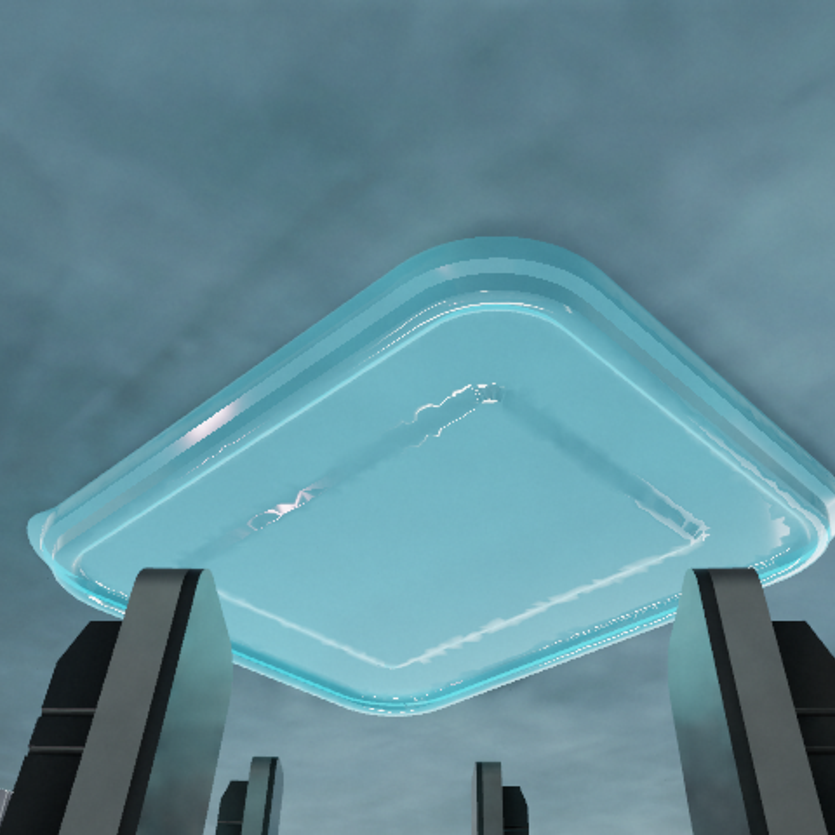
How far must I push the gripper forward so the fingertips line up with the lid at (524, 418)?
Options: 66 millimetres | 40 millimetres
66 millimetres
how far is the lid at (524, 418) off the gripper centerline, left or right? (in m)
0.012 metres to the right.
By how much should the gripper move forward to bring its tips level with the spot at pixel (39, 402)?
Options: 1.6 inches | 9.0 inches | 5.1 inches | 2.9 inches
2.9 inches
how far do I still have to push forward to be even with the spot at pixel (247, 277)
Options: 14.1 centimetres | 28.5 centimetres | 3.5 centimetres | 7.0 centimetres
7.0 centimetres
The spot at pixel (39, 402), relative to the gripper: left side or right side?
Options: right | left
left
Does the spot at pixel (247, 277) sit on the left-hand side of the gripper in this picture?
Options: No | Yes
Yes
